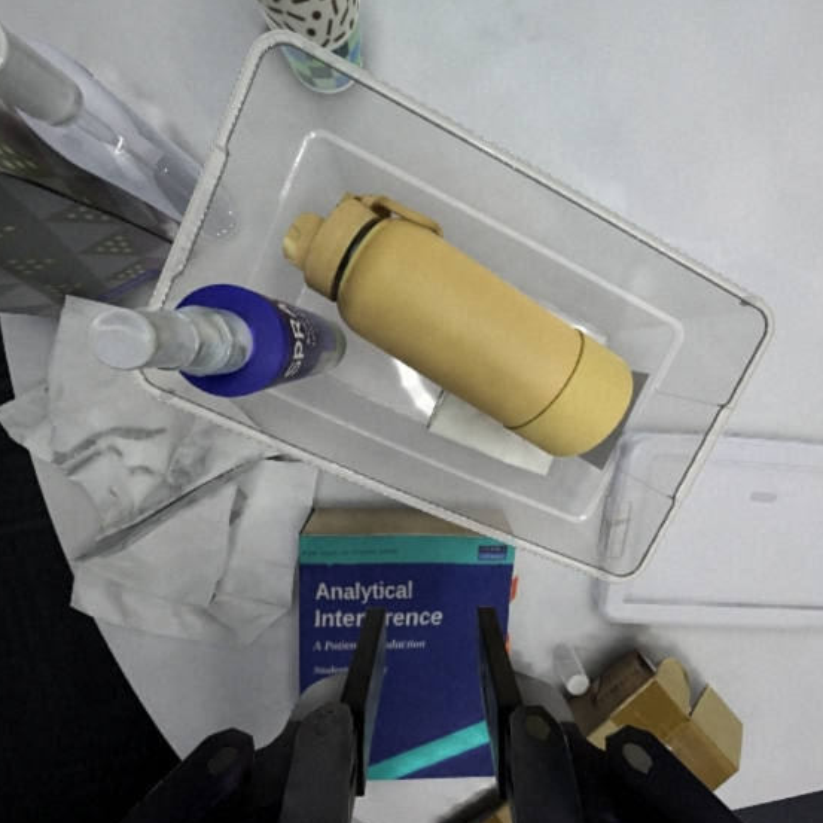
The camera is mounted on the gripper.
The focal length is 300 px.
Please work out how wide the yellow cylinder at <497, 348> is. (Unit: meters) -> 0.085 m.
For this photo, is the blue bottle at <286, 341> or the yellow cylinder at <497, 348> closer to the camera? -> The blue bottle.
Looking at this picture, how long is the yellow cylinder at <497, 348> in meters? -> 0.207 m.
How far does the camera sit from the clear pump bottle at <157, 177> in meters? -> 0.181 m.
